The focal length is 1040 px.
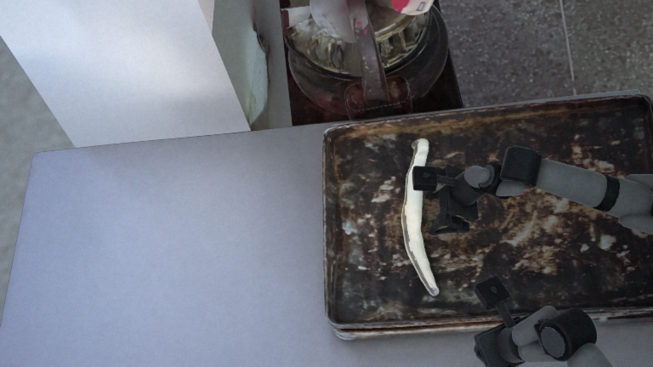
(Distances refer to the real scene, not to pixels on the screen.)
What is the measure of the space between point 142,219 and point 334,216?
43.0cm

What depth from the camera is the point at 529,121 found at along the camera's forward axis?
2081 mm

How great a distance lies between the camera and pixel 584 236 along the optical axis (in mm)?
1938

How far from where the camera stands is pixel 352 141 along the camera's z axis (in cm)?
212.4

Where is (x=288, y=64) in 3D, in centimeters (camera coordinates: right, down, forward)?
(-8.9, -27.8, 244.1)

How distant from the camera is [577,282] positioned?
1890 mm

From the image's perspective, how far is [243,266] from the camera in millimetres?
2086

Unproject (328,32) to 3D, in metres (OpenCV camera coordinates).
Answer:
(0.004, -0.316, 2.181)

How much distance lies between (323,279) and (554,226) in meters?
0.46

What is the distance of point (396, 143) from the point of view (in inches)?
82.94

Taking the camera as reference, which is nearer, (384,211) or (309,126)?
(384,211)

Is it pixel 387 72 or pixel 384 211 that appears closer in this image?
pixel 384 211

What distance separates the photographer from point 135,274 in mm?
2120

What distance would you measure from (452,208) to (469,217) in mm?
39

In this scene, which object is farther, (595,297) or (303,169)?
(303,169)

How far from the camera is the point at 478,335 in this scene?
1.66m

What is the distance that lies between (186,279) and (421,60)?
27.37 inches
